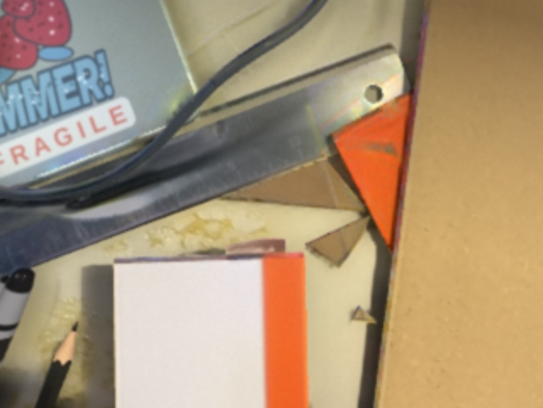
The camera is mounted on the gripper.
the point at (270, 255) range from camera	0.110 m
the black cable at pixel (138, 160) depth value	0.117 m
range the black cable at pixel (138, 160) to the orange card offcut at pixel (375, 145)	0.089 m
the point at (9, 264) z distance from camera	0.133 m
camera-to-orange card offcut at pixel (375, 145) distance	0.133 m
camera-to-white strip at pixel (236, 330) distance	0.110 m
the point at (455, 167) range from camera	0.132 m
